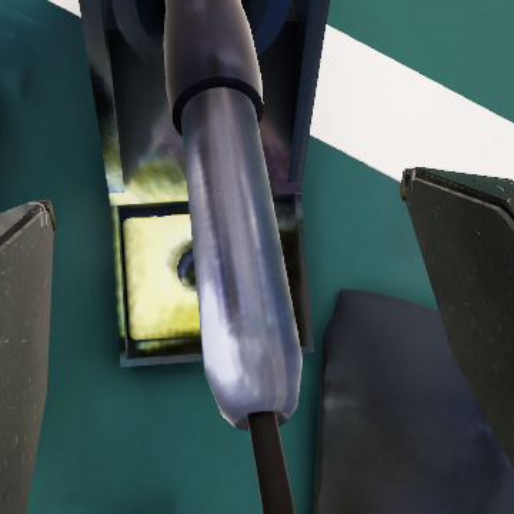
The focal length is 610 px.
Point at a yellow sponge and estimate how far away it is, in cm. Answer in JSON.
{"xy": [156, 289], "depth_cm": 24.2}
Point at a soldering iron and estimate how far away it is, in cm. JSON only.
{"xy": [213, 109], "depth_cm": 12.2}
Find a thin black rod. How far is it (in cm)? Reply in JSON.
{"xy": [279, 489], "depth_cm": 8.2}
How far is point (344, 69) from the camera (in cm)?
26.3
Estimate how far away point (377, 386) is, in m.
0.242
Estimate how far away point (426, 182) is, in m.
0.096
